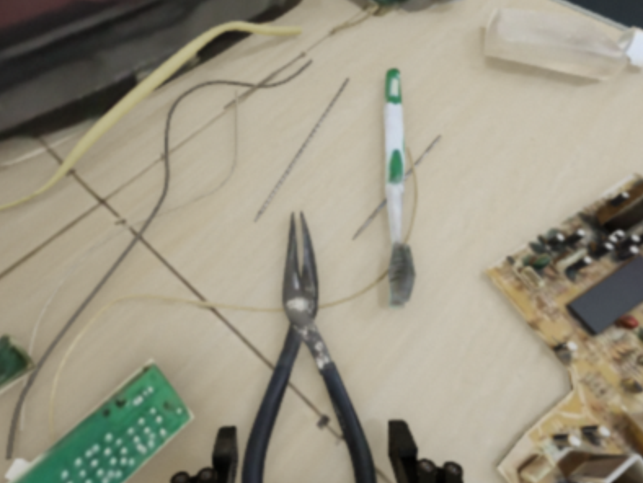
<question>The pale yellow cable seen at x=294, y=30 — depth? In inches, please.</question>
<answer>Around 13.1 inches.</answer>
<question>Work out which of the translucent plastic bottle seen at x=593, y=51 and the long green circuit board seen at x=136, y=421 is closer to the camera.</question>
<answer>The closer one is the long green circuit board.</answer>
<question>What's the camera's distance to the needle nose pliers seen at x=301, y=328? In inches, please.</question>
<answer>It's 8.6 inches away.</answer>
